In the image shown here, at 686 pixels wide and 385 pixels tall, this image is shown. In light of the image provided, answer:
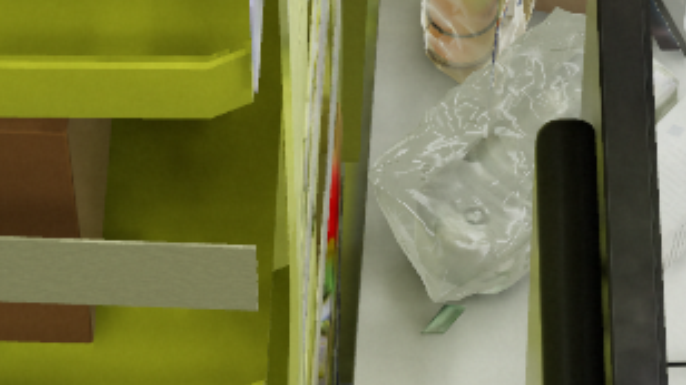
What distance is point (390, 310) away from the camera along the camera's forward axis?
7.479ft

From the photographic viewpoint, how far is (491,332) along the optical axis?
2.273 metres

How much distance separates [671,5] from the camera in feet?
7.636

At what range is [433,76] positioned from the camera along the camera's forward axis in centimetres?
235.9

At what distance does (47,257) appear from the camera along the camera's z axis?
1.331 meters

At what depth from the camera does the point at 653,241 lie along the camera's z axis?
172.9cm

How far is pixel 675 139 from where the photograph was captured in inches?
89.43

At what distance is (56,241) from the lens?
4.331 feet
